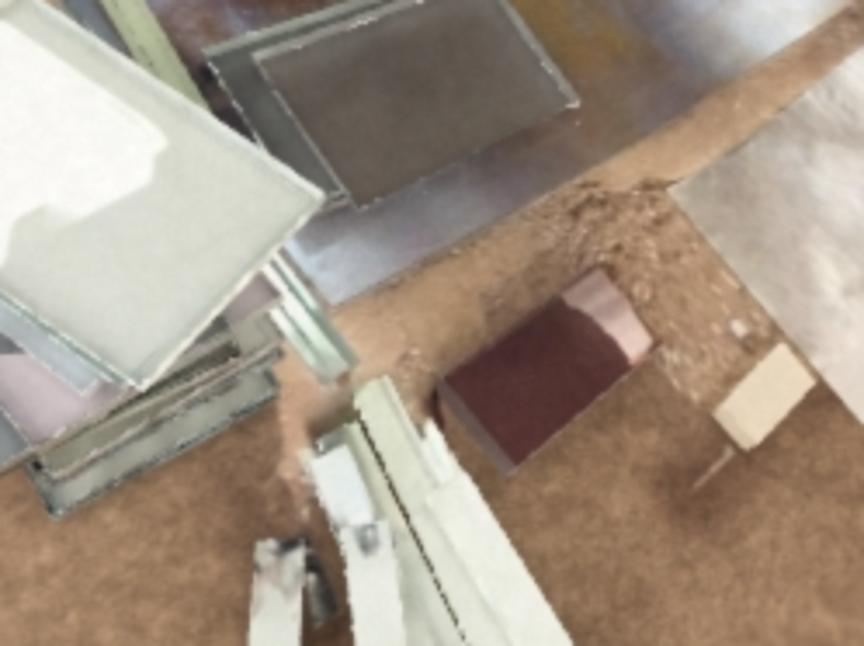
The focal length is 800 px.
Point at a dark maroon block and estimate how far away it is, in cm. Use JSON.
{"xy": [501, 411], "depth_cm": 149.4}
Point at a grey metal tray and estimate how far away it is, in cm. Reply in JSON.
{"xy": [418, 88], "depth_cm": 178.4}
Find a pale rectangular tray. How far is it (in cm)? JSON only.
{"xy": [161, 206], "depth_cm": 123.0}
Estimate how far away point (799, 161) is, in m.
2.053
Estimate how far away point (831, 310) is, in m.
1.910
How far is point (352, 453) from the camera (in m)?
1.478
